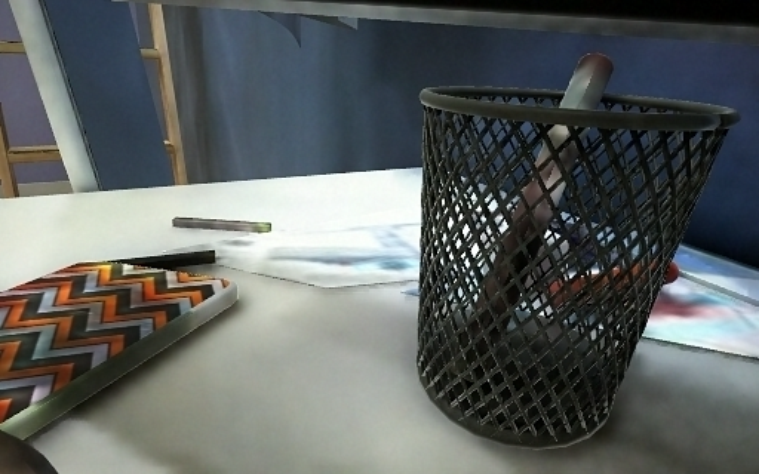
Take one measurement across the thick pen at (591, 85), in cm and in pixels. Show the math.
True size ≈ 1.3 cm
Endpoints: (572, 77), (604, 91)
Size in the image = sqrt((604 - 572)^2 + (91 - 77)^2) = 35 px
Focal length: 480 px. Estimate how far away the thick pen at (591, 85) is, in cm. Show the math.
Depth = focal length * true size / size in the image = 480 * 1.3 / 35 = 17.8 cm
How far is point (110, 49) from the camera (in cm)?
52.1
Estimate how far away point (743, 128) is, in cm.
28.2
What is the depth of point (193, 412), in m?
0.154
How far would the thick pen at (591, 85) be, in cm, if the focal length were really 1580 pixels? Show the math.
Depth = focal length * true size / size in the image = 1580 * 1.3 / 35 = 58.7 cm
